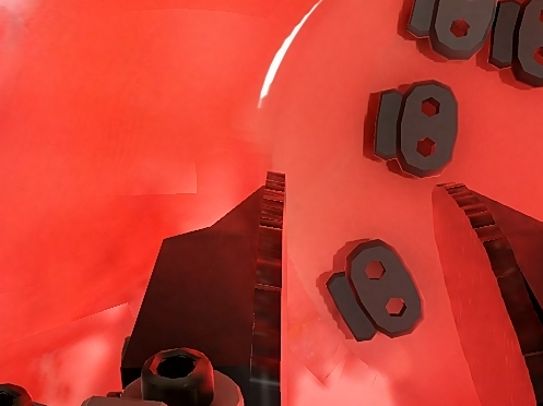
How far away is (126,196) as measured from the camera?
0.564 feet

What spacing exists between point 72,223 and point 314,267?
0.196ft

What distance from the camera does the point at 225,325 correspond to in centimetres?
8.0

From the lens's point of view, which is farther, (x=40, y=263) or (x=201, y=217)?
(x=201, y=217)

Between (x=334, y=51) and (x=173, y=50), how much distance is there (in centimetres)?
3.9

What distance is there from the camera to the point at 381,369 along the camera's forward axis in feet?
0.644

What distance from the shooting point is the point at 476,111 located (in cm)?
19.7

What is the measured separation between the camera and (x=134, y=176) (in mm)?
174

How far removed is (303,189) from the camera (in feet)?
0.652

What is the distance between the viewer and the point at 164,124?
0.599ft

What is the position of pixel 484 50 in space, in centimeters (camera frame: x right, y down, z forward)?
(4.9, -3.5, 19.7)

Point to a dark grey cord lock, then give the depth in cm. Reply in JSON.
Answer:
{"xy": [399, 114], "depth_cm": 19.2}

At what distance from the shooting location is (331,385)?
19.1 centimetres

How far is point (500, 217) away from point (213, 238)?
1.39 inches

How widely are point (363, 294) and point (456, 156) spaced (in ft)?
0.126

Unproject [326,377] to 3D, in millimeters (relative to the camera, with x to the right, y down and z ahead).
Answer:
(12, 38, 191)
